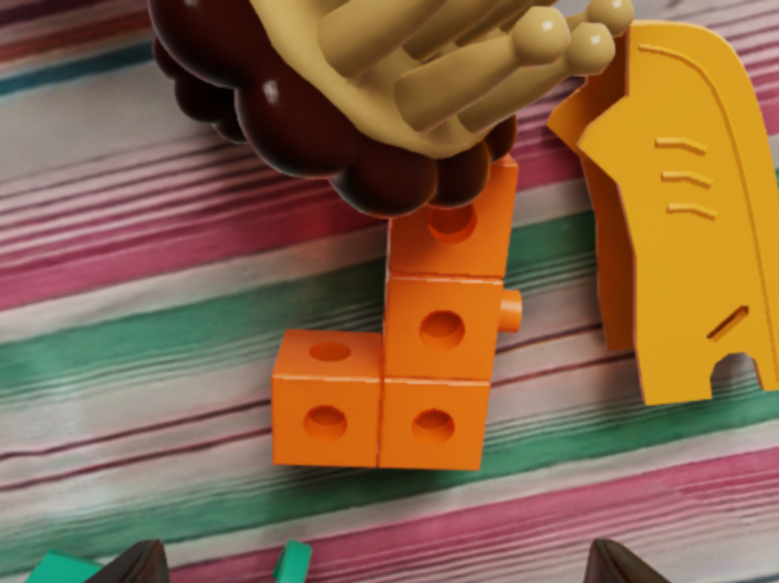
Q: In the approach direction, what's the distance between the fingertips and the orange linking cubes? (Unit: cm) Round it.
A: 4 cm.
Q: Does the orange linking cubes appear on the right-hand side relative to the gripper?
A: Yes.
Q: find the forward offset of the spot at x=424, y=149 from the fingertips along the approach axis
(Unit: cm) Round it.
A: 1 cm.
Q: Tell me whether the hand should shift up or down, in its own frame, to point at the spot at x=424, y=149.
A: Up.
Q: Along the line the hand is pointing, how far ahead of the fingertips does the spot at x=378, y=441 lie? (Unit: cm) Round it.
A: 4 cm.
